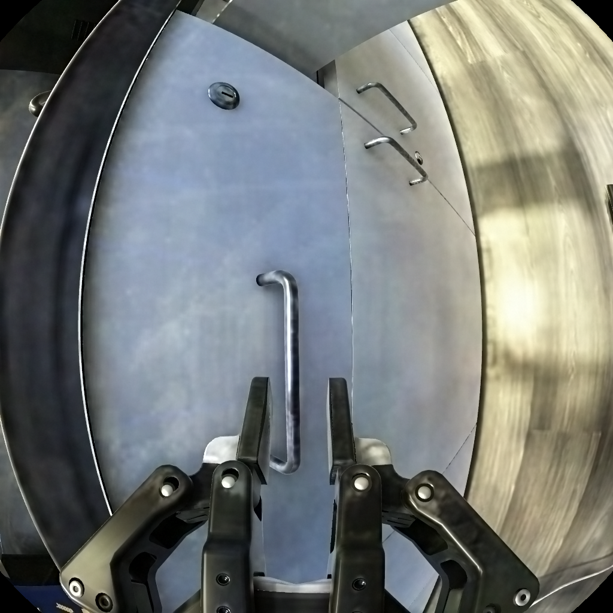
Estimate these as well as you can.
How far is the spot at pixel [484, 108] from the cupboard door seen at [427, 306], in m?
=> Around 0.842 metres.
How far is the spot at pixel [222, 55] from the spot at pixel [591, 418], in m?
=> Around 0.966 metres.
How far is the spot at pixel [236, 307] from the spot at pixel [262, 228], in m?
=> Around 0.048 metres.
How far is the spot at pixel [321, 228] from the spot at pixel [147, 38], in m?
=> Around 0.170 metres.
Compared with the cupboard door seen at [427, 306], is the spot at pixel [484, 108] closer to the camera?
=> nope
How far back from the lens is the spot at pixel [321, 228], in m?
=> The camera is 0.186 metres from the spot at pixel [321, 228].
